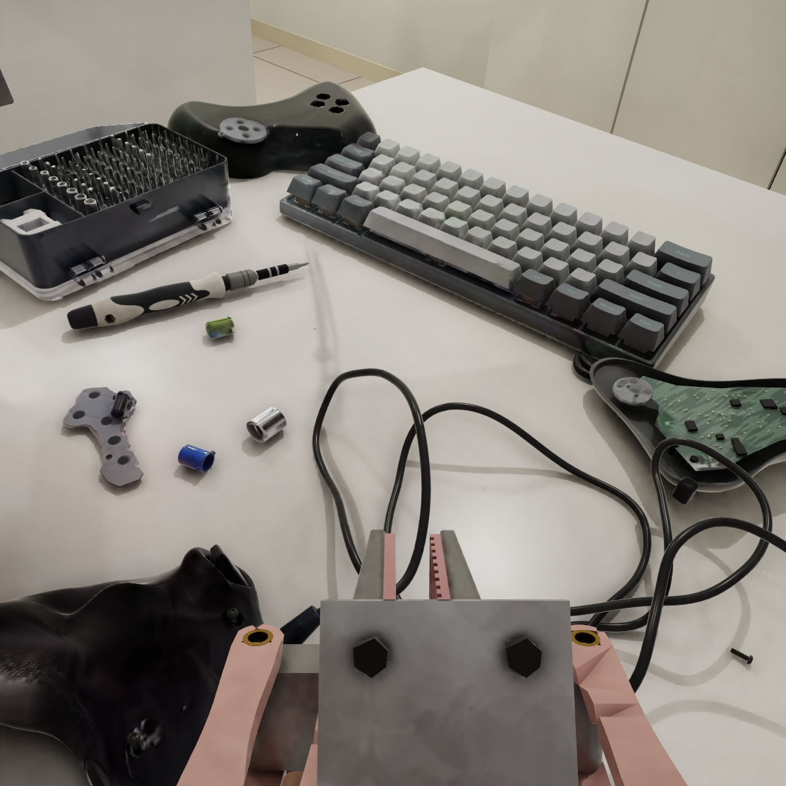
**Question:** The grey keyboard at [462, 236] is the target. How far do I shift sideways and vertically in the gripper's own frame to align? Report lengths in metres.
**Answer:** Move 0.042 metres to the right and 0.091 metres up.

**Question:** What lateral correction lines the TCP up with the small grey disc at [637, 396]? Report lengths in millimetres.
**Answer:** Estimate: 126 millimetres to the right.

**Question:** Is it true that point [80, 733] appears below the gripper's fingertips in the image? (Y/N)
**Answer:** Y.

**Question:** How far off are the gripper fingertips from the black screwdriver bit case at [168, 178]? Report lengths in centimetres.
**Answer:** approx 38.9 centimetres

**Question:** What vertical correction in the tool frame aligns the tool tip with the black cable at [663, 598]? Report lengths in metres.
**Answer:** The TCP, moving up or down in gripper coordinates to center on the black cable at [663, 598], needs to go 0.033 metres down.

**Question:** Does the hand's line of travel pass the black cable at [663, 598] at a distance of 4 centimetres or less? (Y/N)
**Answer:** N

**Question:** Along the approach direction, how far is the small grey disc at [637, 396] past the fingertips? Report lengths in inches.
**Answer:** About 7.3 inches, forward only.

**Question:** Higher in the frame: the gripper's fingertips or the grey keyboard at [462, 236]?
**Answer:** The grey keyboard at [462, 236] is higher in the frame.

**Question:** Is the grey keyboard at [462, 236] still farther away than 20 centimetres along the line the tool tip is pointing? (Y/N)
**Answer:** Y

